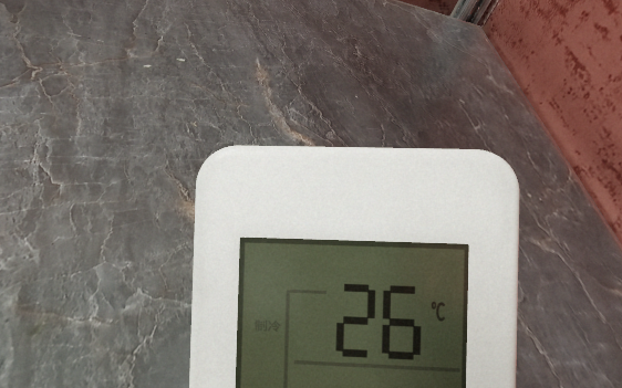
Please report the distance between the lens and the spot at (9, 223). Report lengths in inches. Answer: 9.6
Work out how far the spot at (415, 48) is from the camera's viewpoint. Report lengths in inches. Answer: 21.2
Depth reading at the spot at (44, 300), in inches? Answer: 8.8
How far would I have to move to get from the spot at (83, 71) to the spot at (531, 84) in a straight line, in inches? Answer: 19.2
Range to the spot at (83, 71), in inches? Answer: 13.4
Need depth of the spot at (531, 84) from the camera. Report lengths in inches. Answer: 22.8
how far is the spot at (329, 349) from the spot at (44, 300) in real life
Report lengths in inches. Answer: 7.6
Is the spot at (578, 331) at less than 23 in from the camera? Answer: Yes
